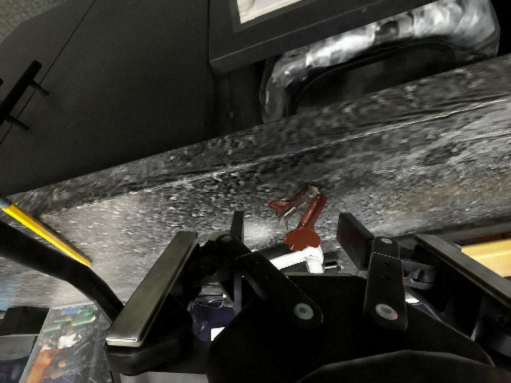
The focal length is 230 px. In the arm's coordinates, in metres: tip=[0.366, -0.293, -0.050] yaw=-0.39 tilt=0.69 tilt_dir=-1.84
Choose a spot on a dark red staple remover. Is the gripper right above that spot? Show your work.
Dark red staple remover: at (310, 204)
Where the gripper would land: (282, 183)
Offset right in the picture ≈ 0.020 m
Offset up in the picture ≈ -0.005 m
Picture right, in the arm's axes = (cos(yaw), sin(yaw)) = (cos(-0.39), sin(-0.39)) = (0.925, -0.380)
Picture up, in the arm's axes = (-sin(yaw), cos(yaw)) = (0.380, 0.925)
Move = offset right * picture right + offset up * picture up = 0.020 * (0.925, -0.380) + (-0.005) * (0.380, 0.925) = (0.017, -0.012) m
Target = tip + move = (0.366, -0.293) + (0.017, -0.012) = (0.383, -0.305) m
Distance to move = sqrt(0.017^2 + (-0.012)^2) = 0.021 m
Lined up (within 0.02 m)? 0.021 >= 0.02, so no
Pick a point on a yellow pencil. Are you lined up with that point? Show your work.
Yellow pencil: at (73, 252)
Where the gripper would land: (282, 183)
Offset right in the picture ≈ -0.226 m
Offset up in the picture ≈ -0.104 m
Picture right, in the arm's axes = (cos(yaw), sin(yaw)) = (cos(-0.39), sin(-0.39)) = (0.925, -0.380)
Picture up, in the arm's axes = (-sin(yaw), cos(yaw)) = (0.380, 0.925)
Move = offset right * picture right + offset up * picture up = -0.226 * (0.925, -0.380) + (-0.104) * (0.380, 0.925) = (-0.249, -0.010) m
Target = tip + move = (0.366, -0.293) + (-0.249, -0.010) = (0.117, -0.303) m
Distance to move = sqrt((-0.249)^2 + (-0.010)^2) = 0.249 m
Lined up (within 0.02 m)? 0.249 >= 0.02, so no
